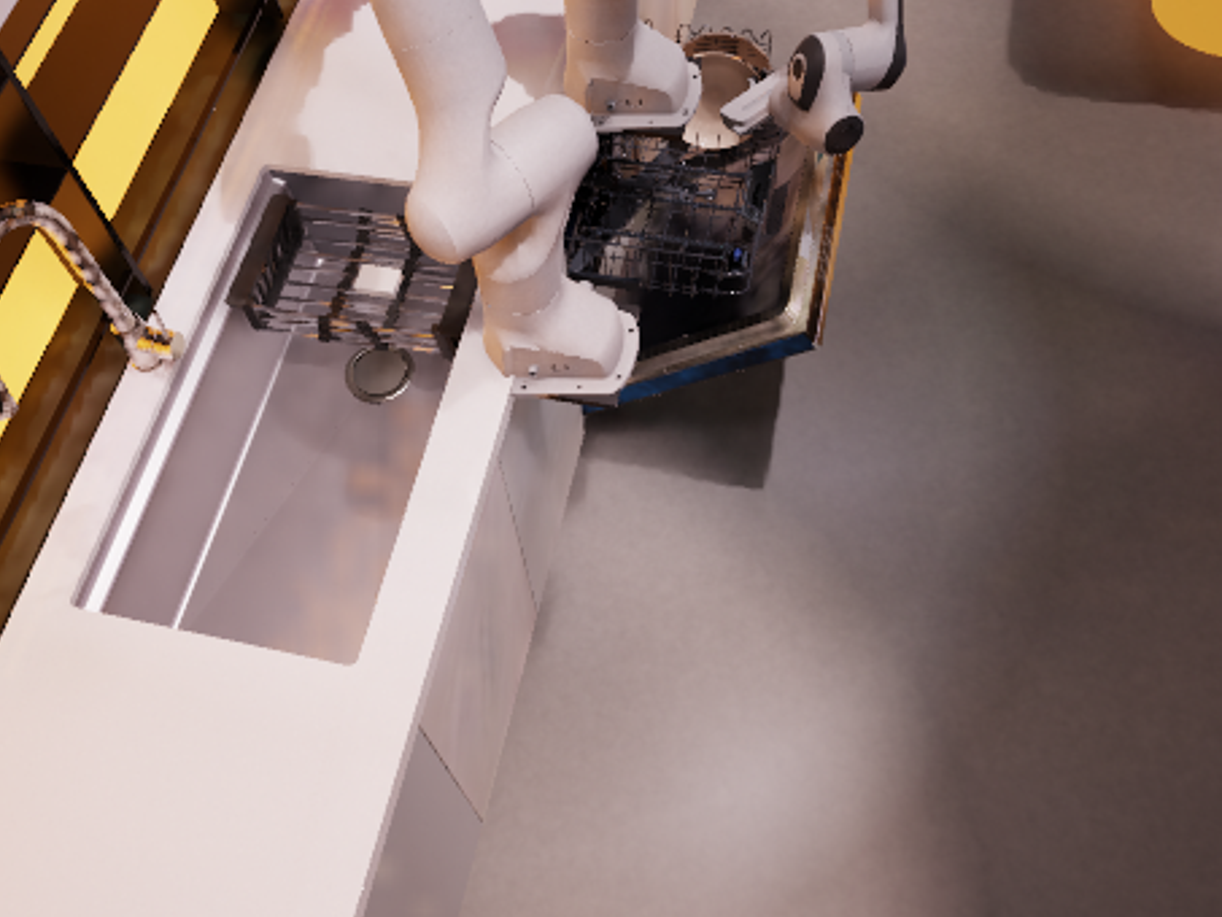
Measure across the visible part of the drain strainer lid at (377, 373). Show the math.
Physical size ≈ 9.0 cm
Opposite edges: (353, 373), (406, 373)
Size in pixels = 406 - 353 = 53 px
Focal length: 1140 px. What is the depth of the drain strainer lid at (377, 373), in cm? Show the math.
Distance = focal length * physical size / size in pixels = 1140 * 9.0 / 53 = 193.6 cm
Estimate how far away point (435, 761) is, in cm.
162.6
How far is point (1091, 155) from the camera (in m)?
2.741
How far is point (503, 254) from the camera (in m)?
1.419
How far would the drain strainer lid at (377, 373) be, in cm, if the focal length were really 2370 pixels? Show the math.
Distance = focal length * physical size / size in pixels = 2370 * 9.0 / 53 = 402.5 cm
